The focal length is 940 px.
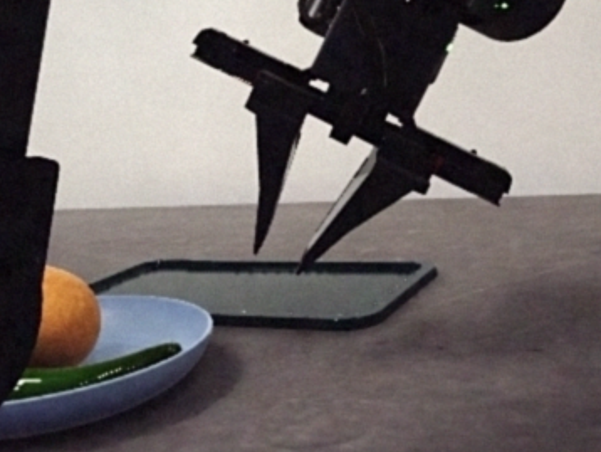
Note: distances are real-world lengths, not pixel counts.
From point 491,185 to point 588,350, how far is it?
10.7 cm

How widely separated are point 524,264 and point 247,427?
0.338 meters

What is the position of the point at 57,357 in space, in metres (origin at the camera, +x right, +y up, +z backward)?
(-0.124, -0.066, -0.479)

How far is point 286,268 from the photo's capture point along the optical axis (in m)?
0.758

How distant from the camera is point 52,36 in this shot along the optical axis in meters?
1.237

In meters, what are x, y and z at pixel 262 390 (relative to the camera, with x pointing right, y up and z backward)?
(-0.020, -0.083, -0.488)

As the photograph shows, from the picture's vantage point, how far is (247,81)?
0.470 m

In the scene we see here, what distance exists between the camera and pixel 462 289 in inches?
25.81

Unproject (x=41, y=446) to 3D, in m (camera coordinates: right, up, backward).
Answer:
(-0.120, -0.101, -0.438)

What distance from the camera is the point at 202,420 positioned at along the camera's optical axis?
0.454 meters

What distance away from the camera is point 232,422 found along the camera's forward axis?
17.66 inches

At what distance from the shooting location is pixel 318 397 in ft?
1.550

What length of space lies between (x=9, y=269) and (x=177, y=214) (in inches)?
36.34

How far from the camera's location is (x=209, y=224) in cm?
103.4

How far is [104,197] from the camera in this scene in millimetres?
1252
